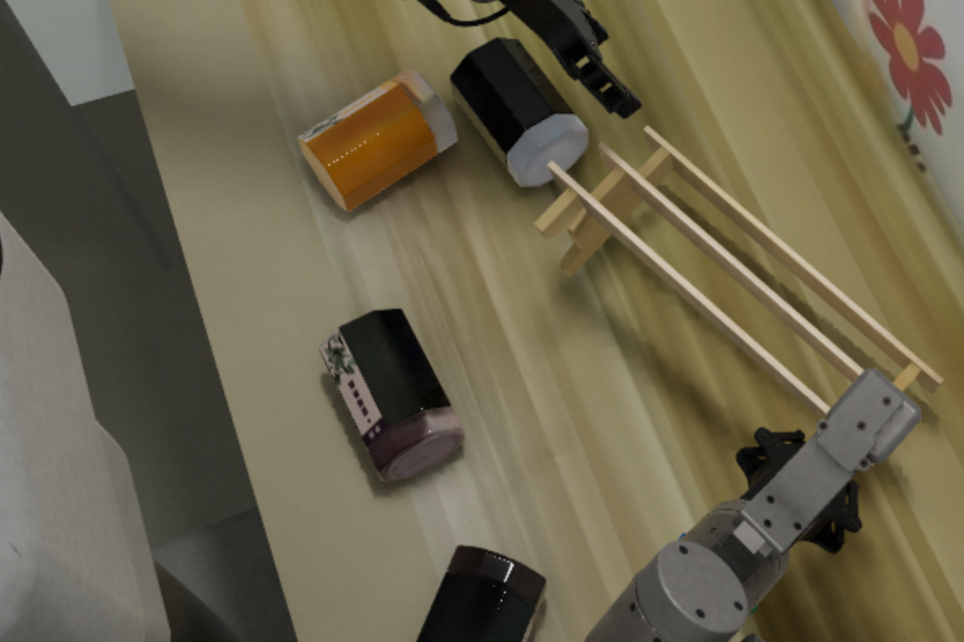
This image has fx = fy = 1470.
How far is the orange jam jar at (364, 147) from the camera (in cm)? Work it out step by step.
Actual size ≈ 10.5 cm
Endpoints: (318, 177), (420, 113)
Apparent size = √((420 - 318)² + (177 - 113)²) = 120 px
Depth = focal length · actual size / apparent size = 1470 · 10.5 / 120 = 128.6 cm
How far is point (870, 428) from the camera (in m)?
0.83
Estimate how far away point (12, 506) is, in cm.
57.3
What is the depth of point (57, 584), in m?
0.59
